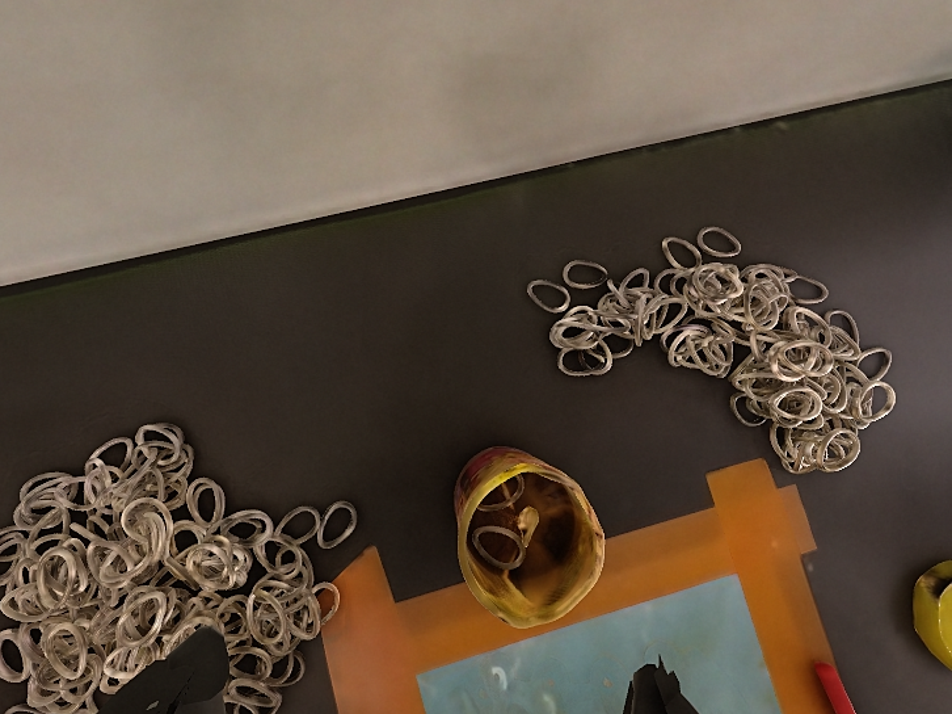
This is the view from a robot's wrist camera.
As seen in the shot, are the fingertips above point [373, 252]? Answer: No.
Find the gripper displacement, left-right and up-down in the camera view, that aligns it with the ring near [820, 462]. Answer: 223 mm to the right, then 2 mm up.
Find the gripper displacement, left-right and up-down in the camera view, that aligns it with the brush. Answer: 237 mm to the right, then 140 mm down.
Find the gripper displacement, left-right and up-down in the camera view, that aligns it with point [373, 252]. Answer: 47 mm to the left, then 125 mm up.
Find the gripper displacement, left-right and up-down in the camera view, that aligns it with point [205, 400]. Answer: 155 mm to the left, then 30 mm up.
